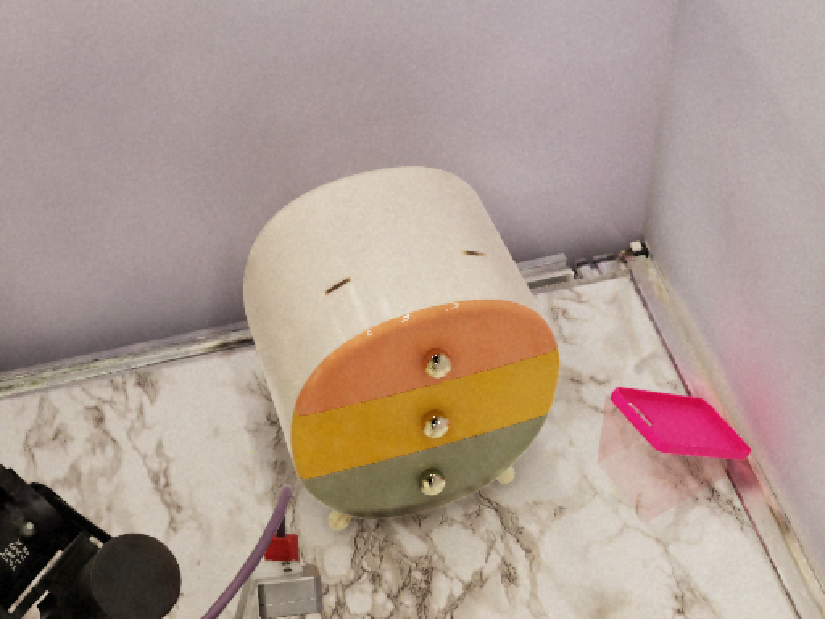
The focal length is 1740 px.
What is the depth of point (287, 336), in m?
1.386
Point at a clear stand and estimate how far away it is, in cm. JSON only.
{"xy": [629, 471], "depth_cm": 150.6}
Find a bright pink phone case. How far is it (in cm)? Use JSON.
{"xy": [674, 431], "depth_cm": 151.2}
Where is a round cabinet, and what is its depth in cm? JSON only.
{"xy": [397, 415], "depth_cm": 139.8}
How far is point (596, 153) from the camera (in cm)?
170.7
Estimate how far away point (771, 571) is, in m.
1.481
